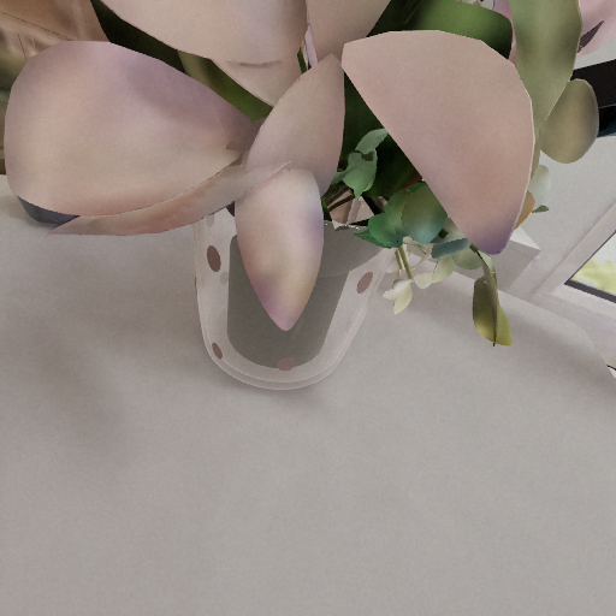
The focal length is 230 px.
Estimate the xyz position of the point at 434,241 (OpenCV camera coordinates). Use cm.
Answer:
(3.8, -2.0, 7.0)

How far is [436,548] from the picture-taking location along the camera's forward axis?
0.265ft

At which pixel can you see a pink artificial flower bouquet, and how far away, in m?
[421, 67], 0.024 m

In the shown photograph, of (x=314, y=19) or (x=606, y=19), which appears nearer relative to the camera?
(x=314, y=19)

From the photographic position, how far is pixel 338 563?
2.84 inches

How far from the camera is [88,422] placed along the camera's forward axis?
0.09 meters

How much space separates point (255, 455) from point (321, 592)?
0.138ft

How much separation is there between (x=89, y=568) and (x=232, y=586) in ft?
0.12

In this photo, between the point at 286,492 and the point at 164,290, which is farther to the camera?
the point at 164,290

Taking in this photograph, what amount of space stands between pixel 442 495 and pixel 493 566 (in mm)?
22

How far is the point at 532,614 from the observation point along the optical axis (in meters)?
0.07

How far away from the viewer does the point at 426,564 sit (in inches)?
3.01

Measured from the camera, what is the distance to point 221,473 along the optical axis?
0.277 ft

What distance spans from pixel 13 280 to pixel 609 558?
1.038 ft

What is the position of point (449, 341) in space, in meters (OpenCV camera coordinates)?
(0.117, 0.027, 0.191)

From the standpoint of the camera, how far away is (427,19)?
1.70 inches

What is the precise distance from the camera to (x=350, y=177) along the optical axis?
0.07 meters

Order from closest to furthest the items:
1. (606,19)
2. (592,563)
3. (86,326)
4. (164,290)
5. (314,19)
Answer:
(314,19) < (606,19) < (592,563) < (86,326) < (164,290)
